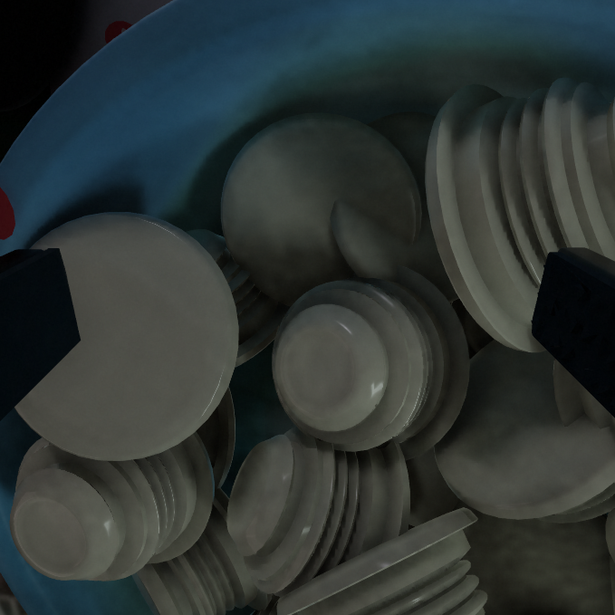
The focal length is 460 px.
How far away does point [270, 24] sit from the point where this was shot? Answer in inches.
roughly 4.6 inches
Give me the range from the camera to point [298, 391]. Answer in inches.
roughly 6.5 inches
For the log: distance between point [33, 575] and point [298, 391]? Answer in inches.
roughly 6.3 inches
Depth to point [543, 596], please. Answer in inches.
roughly 7.6 inches
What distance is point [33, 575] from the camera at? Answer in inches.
roughly 8.3 inches
